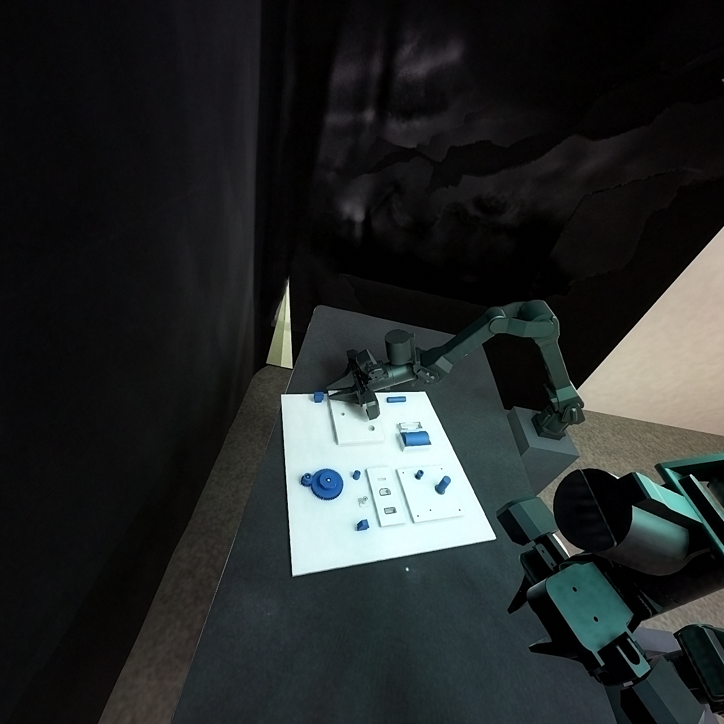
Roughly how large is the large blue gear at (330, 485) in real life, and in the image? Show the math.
True size ≈ 6.1 cm
Opposite edges: (311, 482), (343, 487)
Size in pixels = √((343 − 311)² + (487 − 482)²) = 32 px
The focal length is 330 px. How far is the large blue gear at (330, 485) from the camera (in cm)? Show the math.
Depth = focal length × true size / size in pixels = 330 × 6.1 / 32 = 62.9 cm
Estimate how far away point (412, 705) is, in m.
0.441
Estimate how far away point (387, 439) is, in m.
0.756
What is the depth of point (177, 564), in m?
1.224
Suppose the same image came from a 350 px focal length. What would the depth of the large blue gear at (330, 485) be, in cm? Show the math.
Depth = focal length × true size / size in pixels = 350 × 6.1 / 32 = 66.7 cm
